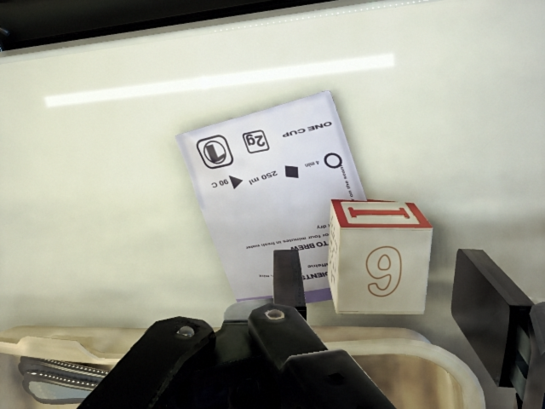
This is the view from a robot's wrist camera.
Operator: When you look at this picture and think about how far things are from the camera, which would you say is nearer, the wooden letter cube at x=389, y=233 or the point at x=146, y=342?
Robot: The point at x=146, y=342.
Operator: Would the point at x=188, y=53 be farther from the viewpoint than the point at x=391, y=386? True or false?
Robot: False.
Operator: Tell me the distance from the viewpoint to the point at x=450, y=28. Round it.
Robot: About 18 cm.
